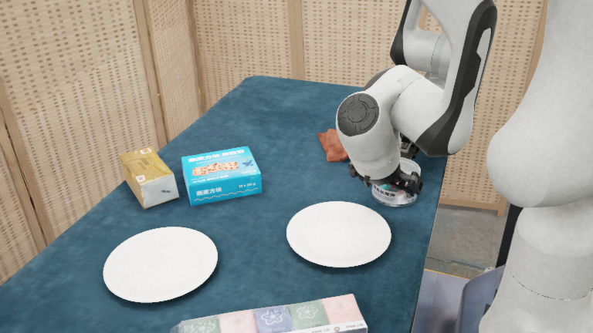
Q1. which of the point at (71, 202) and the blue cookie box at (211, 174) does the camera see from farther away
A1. the point at (71, 202)

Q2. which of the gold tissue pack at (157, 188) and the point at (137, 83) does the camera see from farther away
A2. the point at (137, 83)

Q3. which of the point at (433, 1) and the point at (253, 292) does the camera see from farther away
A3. the point at (253, 292)

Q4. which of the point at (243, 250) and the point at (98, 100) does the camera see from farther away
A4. the point at (98, 100)

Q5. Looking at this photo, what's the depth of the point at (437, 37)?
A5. approx. 1216 millimeters

